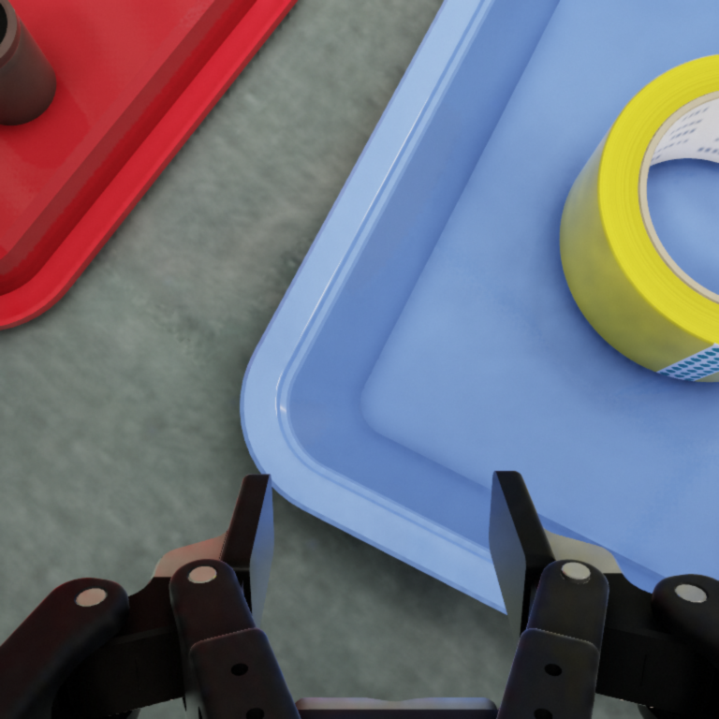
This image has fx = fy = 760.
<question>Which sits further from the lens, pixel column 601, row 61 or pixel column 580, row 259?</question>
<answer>Pixel column 601, row 61</answer>
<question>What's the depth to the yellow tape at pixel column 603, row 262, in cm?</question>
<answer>26.2 cm</answer>
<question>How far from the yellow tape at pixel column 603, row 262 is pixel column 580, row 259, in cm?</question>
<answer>1.9 cm</answer>
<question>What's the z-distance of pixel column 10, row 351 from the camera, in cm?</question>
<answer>29.9 cm</answer>
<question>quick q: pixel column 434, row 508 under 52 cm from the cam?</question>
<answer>Yes</answer>
